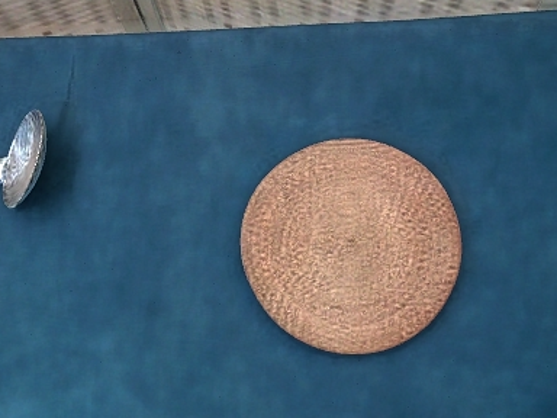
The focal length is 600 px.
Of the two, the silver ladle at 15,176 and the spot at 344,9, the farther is the spot at 344,9.
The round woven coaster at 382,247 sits 41.7 cm from the camera.
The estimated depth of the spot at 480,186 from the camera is 43.3 cm.
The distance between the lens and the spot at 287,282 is 41.3 cm.
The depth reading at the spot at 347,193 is 43.1 cm.
